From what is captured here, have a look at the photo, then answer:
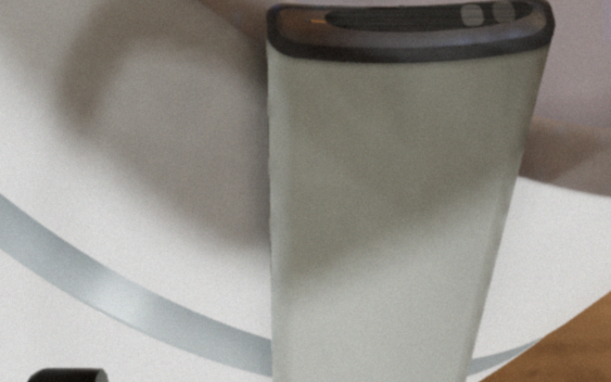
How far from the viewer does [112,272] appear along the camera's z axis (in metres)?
0.183

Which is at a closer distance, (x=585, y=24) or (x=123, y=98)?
(x=123, y=98)

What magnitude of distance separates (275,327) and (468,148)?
50 mm

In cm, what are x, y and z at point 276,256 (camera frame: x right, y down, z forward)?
(-0.4, 0.9, 15.8)

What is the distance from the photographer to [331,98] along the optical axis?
0.129m

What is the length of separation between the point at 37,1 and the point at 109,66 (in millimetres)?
12

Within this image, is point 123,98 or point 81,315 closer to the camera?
point 123,98

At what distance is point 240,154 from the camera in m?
0.156

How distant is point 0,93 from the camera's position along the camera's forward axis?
163mm

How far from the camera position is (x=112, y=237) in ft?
0.564

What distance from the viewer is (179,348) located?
189mm

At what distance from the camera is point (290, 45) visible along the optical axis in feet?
0.408

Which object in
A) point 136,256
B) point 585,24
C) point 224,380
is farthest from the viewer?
point 585,24

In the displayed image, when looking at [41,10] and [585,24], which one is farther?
[585,24]

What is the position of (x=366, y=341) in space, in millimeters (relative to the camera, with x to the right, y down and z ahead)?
(9, 22, 172)

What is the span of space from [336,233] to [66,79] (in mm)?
41

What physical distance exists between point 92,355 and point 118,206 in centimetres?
3.7

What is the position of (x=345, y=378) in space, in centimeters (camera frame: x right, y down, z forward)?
(0.6, 2.9, 18.1)

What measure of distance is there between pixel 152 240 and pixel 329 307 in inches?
1.09

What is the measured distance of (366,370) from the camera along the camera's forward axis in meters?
0.179

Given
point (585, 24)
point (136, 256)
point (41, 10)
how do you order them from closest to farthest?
1. point (41, 10)
2. point (136, 256)
3. point (585, 24)

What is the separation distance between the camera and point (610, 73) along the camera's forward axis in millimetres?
211

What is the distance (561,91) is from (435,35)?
0.260ft
